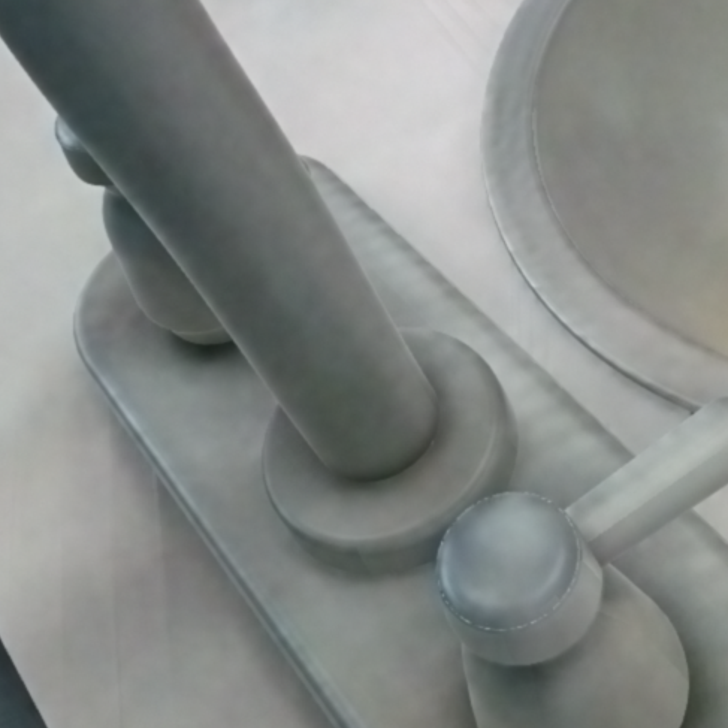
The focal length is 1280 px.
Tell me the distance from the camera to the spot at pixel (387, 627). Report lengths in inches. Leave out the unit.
7.4
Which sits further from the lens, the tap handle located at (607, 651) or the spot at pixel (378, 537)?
spot at pixel (378, 537)
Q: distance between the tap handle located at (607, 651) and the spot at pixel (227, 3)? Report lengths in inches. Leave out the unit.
8.1
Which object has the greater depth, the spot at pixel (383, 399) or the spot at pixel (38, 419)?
spot at pixel (38, 419)
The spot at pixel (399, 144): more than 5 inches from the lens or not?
Yes
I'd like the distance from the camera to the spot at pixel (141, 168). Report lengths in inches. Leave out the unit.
5.4
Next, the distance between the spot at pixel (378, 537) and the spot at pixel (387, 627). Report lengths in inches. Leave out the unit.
0.5
